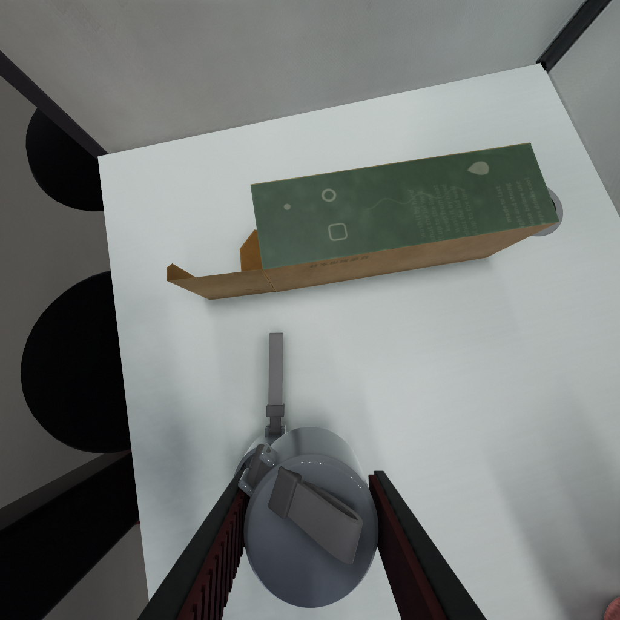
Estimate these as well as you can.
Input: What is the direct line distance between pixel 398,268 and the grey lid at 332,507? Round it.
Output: 18 cm
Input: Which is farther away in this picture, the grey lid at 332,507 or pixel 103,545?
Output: Pixel 103,545
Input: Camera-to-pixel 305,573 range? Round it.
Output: 8 cm
